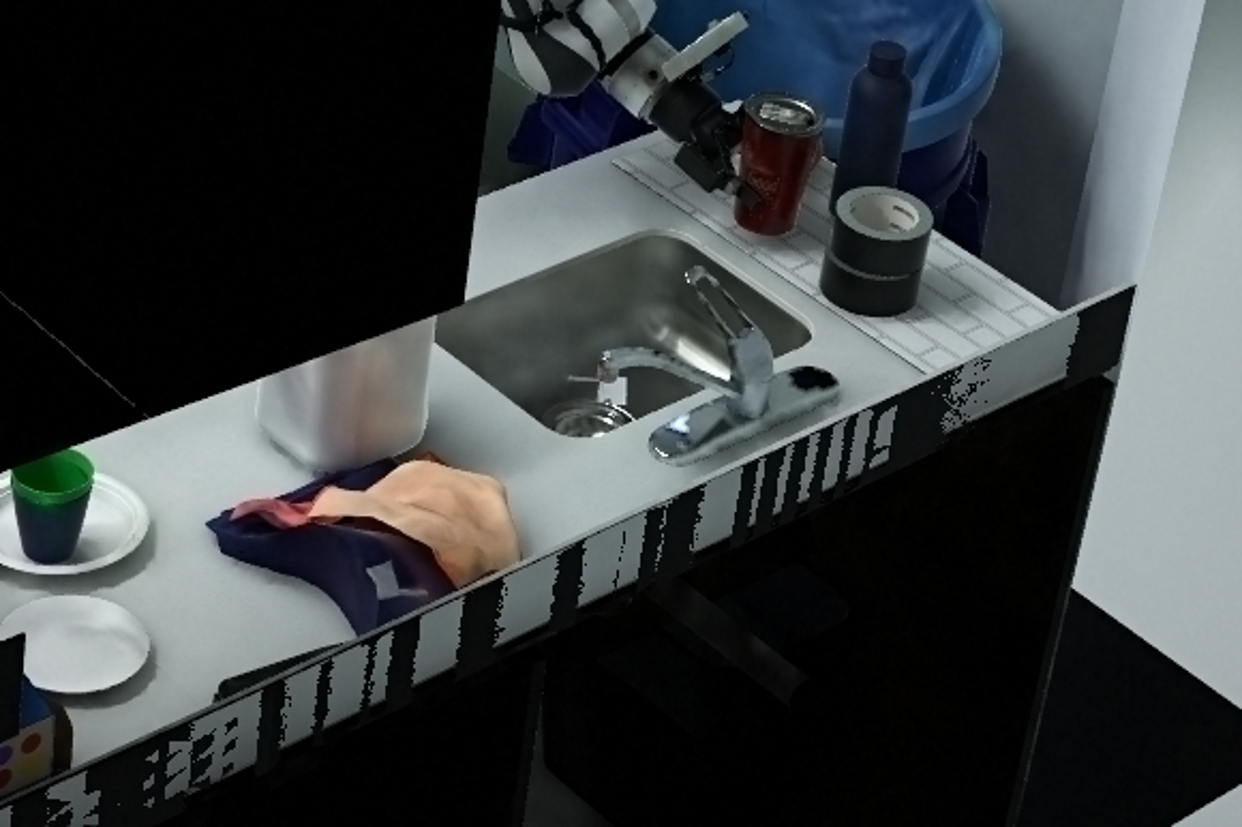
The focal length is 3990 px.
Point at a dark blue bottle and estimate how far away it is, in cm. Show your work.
Location: (881, 148)
Endpoints: (841, 138), (903, 149)
Apparent size = sqrt((903 - 841)**2 + (149 - 138)**2) = 63 px
Physical size ~ 7.1 cm
Depth = focal length * physical size / apparent size = 3990 * 7.1 / 63 = 449.7 cm
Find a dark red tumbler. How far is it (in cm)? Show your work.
Location: (778, 161)
Endpoints: (739, 170), (806, 185)
Apparent size = sqrt((806 - 739)**2 + (185 - 170)**2) = 69 px
Physical size ~ 7.8 cm
Depth = focal length * physical size / apparent size = 3990 * 7.8 / 69 = 451.0 cm
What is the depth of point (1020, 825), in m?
5.10
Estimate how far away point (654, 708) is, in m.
4.80
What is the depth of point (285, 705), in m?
3.67
